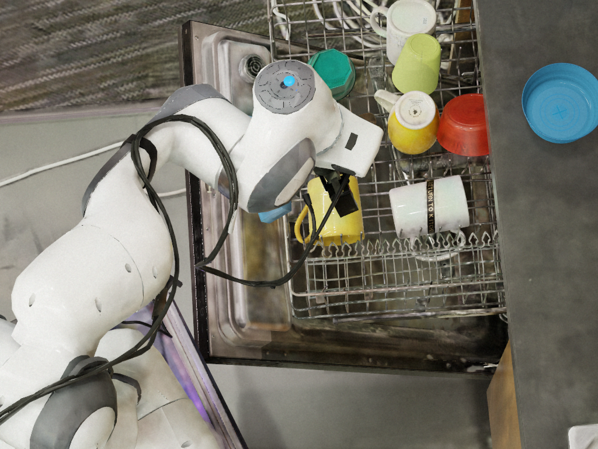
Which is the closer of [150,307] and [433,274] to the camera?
[150,307]

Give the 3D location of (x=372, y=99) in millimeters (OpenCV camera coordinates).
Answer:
(137, -233, 2763)

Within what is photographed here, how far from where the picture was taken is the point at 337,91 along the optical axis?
2.431 metres

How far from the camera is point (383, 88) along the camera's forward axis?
99.37 inches

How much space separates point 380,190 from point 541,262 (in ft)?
2.058

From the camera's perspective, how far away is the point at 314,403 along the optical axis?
116.18 inches

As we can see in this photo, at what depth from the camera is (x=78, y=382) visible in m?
1.473

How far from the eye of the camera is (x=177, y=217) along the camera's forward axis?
3072mm

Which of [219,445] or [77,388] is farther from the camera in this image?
[219,445]

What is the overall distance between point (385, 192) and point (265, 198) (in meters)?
0.744

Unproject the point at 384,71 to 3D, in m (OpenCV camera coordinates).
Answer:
(0.143, -0.256, 2.474)

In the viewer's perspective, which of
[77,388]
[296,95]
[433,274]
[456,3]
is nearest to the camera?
[77,388]

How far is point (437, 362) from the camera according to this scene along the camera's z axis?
8.774ft

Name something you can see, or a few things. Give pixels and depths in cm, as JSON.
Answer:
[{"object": "dishwasher dish rack", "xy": [417, 166], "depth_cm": 247.1}, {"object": "light green cup", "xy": [412, 74], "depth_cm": 238.6}, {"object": "blue bowl", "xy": [546, 96], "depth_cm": 219.6}]

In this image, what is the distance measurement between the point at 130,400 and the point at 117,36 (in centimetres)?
160.4

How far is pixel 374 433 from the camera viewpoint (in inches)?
115.30

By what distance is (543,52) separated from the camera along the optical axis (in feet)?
7.281

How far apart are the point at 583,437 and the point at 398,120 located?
1.954 ft
